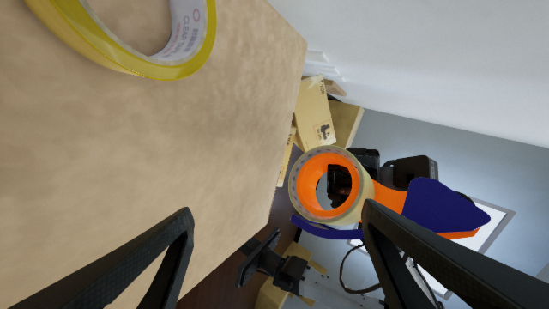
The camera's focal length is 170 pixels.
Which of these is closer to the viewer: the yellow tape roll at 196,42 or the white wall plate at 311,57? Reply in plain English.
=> It looks like the yellow tape roll is nearer.
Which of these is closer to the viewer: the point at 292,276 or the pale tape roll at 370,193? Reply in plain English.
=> It looks like the pale tape roll at 370,193 is nearer.
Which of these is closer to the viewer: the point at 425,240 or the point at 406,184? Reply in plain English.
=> It looks like the point at 425,240 is nearer.
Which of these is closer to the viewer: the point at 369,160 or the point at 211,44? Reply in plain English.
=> It looks like the point at 211,44 is nearer.
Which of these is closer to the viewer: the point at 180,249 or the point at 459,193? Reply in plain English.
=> It looks like the point at 180,249 is nearer.
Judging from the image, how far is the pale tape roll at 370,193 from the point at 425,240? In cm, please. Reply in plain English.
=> Roughly 13.1 cm in a straight line.
